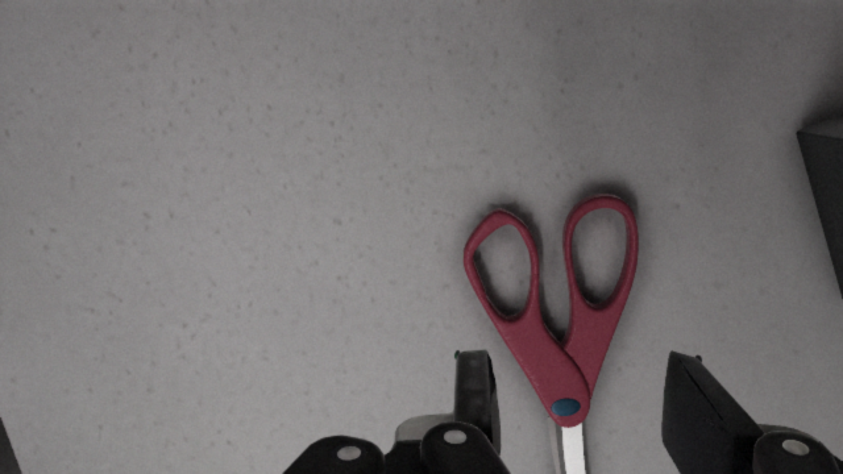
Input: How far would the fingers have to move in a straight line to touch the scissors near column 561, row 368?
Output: 11.0 cm
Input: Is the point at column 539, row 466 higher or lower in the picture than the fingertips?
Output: lower
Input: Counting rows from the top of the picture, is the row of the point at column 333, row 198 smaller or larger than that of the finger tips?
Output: smaller
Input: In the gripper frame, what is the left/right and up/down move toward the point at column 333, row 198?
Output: left: 7.9 cm and up: 2.8 cm
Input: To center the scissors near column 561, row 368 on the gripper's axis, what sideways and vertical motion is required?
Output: right: 1.5 cm and down: 4.1 cm
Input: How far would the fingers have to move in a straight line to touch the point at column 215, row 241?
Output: 17.0 cm
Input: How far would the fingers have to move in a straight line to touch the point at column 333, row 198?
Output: 13.8 cm
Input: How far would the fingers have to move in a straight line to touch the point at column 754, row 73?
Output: 15.7 cm
